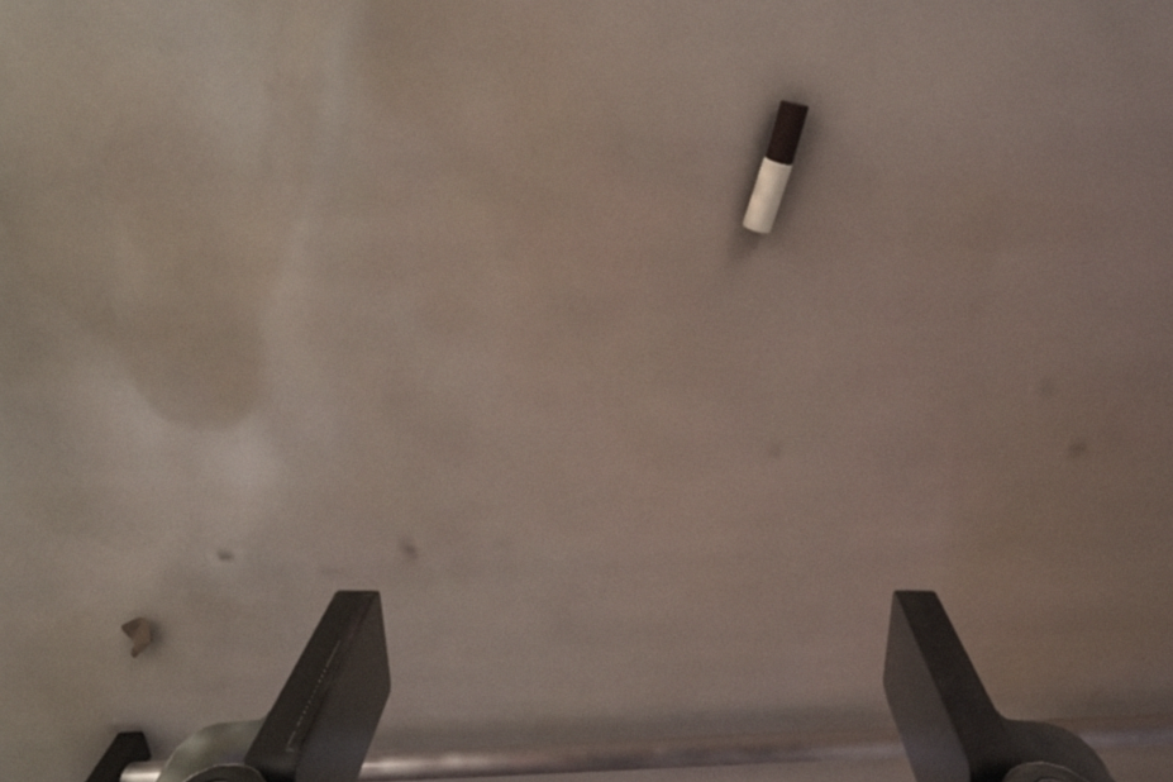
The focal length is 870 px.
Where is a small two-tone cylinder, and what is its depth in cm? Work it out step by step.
Location: (764, 213)
Opposite edges: (756, 231), (795, 101)
Size in pixels = √((795 − 756)² + (231 − 101)²) = 136 px
True size ≈ 4.5 cm
Distance = focal length × true size ÷ size in pixels = 870 × 4.5 ÷ 136 = 28.8 cm
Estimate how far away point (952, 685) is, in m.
0.122
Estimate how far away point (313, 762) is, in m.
0.115
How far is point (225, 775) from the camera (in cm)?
10.4
